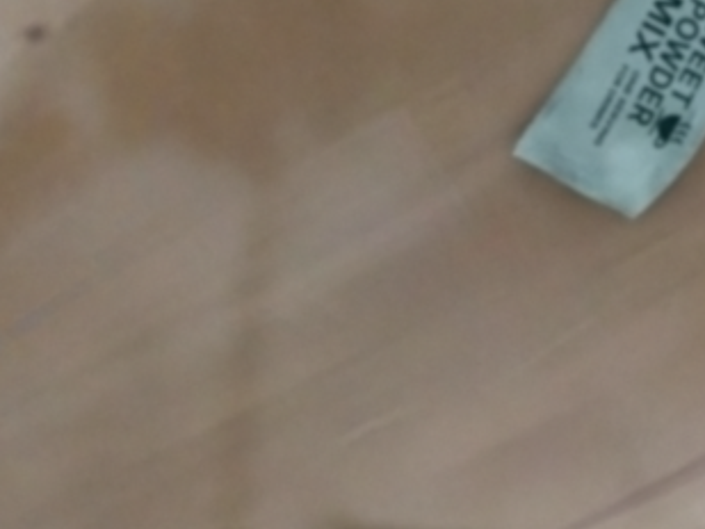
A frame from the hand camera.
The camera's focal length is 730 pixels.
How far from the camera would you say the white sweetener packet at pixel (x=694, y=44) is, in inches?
Roughly 4.9 in from the viewpoint.
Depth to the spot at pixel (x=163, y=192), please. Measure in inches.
About 5.6 in.
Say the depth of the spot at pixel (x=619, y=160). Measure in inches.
It's roughly 5.4 in from the lens.
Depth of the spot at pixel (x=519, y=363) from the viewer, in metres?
0.170 m, roughly.
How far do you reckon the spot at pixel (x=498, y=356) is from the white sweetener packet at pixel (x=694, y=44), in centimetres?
About 8.3 cm, straight-line.
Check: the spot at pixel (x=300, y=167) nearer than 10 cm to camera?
no
